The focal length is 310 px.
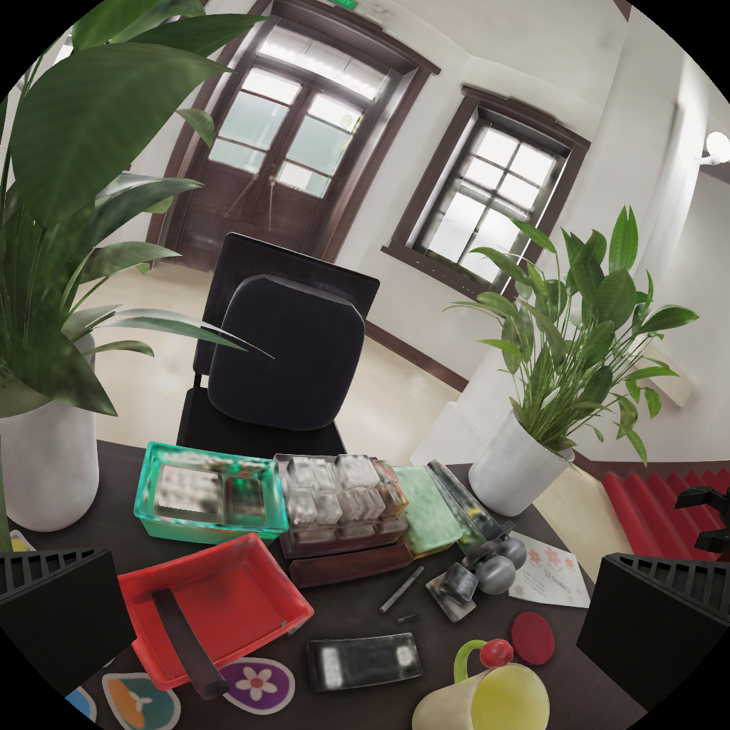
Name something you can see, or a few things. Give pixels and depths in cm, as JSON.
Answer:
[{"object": "long dark red block", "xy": [363, 562], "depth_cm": 29.0}, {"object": "small black box", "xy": [383, 659], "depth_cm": 19.5}, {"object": "potted plant", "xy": [33, 324], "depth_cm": 13.3}, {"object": "dark rectangular bar", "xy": [181, 639], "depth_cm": 12.4}]

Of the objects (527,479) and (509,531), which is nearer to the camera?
(509,531)

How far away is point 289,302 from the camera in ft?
2.261

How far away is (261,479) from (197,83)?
358 millimetres

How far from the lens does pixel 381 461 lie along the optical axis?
383mm

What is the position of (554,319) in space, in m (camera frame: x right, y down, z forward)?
(0.382, -0.093, 0.537)

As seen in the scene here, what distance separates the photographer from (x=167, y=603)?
0.519ft

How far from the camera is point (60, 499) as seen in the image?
0.151 metres

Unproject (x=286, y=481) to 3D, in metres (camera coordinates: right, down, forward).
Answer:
(-0.087, 0.129, 0.319)

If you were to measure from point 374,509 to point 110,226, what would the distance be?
35.3cm

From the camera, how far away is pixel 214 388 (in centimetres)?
70.3

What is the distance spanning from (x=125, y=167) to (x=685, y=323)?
2.133 feet

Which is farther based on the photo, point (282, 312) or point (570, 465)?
point (282, 312)

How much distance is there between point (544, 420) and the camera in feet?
1.591

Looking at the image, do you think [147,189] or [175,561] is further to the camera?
[175,561]

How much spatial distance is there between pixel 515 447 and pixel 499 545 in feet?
0.574

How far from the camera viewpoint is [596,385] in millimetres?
433

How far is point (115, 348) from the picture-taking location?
0.198 m
